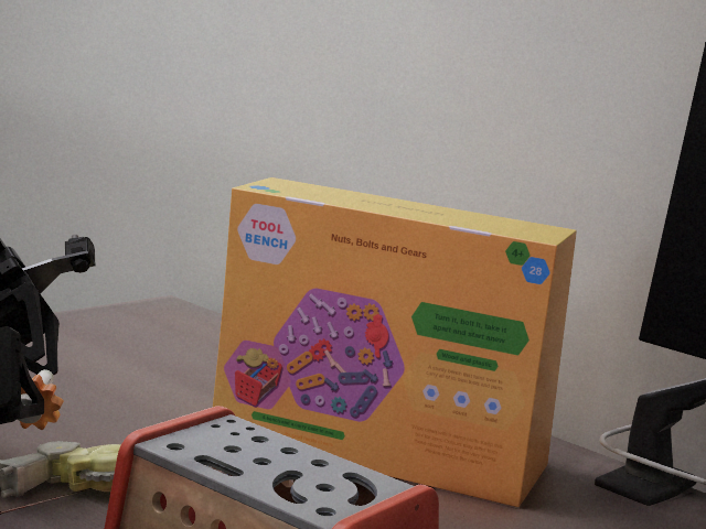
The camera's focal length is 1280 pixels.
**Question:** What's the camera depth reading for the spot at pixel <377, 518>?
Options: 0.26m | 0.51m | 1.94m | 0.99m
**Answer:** 0.99m

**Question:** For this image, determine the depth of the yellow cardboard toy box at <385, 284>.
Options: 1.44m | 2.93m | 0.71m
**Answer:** 1.44m

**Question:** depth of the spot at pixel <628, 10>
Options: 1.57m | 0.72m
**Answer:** 1.57m

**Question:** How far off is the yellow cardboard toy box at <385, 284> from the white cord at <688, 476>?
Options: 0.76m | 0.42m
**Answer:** 0.42m

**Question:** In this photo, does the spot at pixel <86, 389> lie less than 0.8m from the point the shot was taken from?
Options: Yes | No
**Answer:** No

